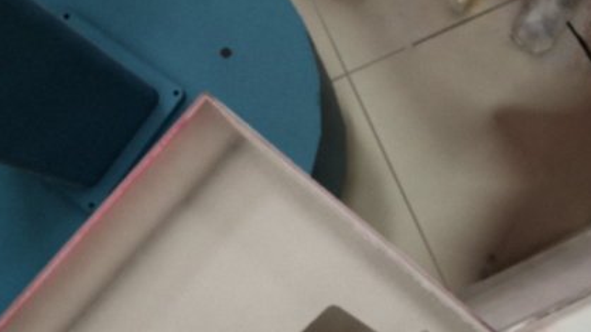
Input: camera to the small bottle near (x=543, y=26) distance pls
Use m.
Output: About 0.876 m
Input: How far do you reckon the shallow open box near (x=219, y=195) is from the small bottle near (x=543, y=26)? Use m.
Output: About 0.841 m
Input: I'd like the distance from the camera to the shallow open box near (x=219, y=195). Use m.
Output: About 0.184 m
